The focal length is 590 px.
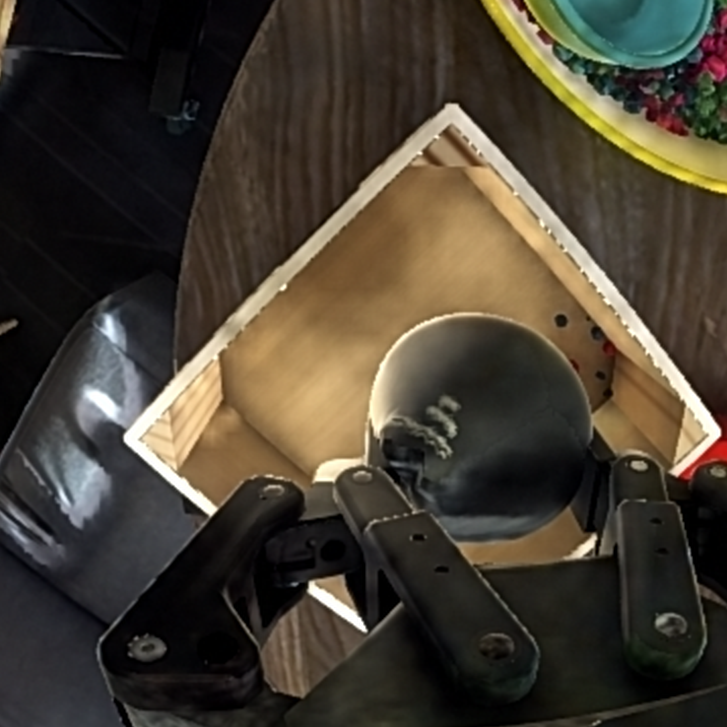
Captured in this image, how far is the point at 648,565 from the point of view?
0.270 feet

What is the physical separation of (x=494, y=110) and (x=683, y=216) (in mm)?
84

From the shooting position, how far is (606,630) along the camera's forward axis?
0.078 metres

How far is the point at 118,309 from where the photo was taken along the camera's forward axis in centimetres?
97.2

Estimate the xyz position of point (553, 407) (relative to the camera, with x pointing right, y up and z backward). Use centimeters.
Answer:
(4.4, -1.0, -13.1)

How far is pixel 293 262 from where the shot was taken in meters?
0.147

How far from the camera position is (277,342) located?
0.215 m

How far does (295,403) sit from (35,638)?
1.105 m

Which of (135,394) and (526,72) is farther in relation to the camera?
(135,394)

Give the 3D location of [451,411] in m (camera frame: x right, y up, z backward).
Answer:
(0.020, -0.011, -0.130)

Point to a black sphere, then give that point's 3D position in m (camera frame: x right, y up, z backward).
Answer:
(459, 411), at (0.021, -0.011, -0.130)

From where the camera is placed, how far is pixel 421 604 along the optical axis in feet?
0.260

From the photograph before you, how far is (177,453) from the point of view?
0.169 metres

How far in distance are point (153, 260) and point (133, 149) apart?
0.828ft

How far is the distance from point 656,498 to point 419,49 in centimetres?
16.1

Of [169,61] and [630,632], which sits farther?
[169,61]

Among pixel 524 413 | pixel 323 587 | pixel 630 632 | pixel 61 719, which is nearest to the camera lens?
pixel 630 632

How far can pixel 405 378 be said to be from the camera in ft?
0.459
